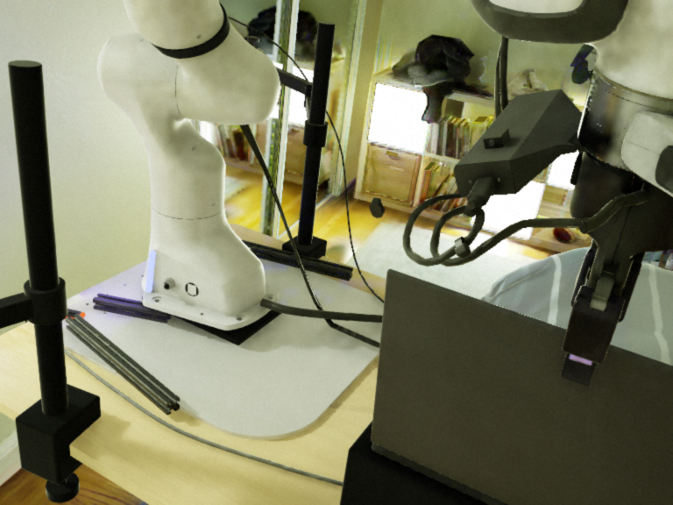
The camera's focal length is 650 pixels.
Judging by depth only, is the point at (x=454, y=335) nearer to the viewer than the point at (x=669, y=175)? Return a boolean. Answer: false
Could you estimate how far the point at (x=136, y=120) is from the camera in cm? Answer in a sentence. Answer: The z-distance from the camera to the point at (x=136, y=120) is 90.7 centimeters.
Looking at this photo, what's the depth of the point at (x=448, y=359) in cm? Answer in a sentence. Answer: The range from the camera to the point at (x=448, y=359) is 57.0 centimeters.
In this picture, how far from the camera is the point at (x=519, y=481) in cm? Tell me briefly. Answer: The point at (x=519, y=481) is at a depth of 60.6 centimeters.
In the actual world, the point at (x=136, y=120) is how far from the point at (x=454, y=335) in cm? Answer in a sentence. Answer: A straight line from the point at (x=136, y=120) to the point at (x=454, y=335) would be 57.9 centimeters long.
If you stretched a string from the point at (x=519, y=481) straight to the point at (x=448, y=359), how long would it be in cm? Answer in a sentence. Answer: A string stretched from the point at (x=519, y=481) to the point at (x=448, y=359) would measure 14.5 centimeters.
Give the depth of the point at (x=431, y=469) relative to the camera. I need it in cm. Tell me briefly. Answer: The camera depth at the point at (x=431, y=469) is 66.8 centimeters.
